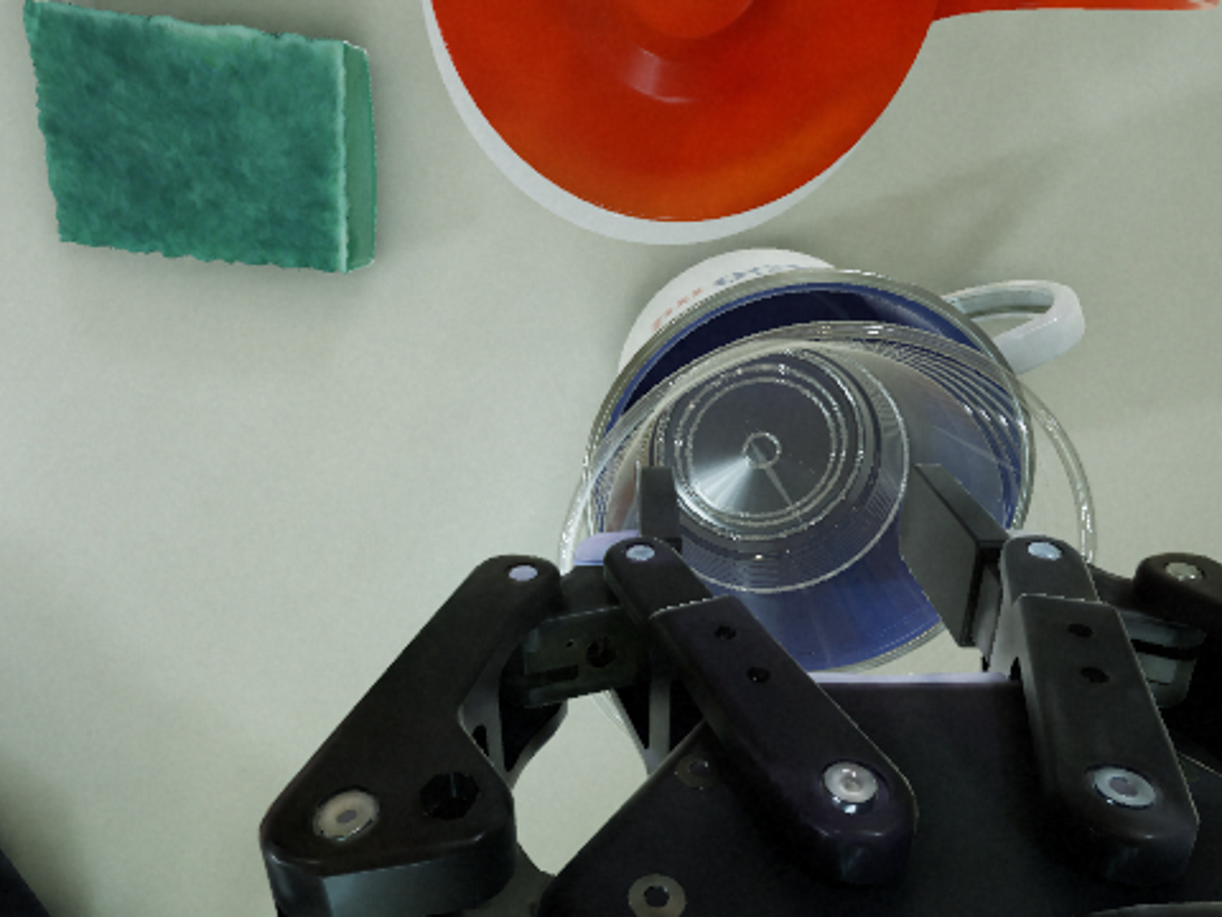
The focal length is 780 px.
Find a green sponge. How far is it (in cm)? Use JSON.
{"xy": [197, 161], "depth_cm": 21.0}
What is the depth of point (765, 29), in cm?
6.2
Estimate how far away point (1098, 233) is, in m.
0.234
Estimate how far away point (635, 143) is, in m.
0.066
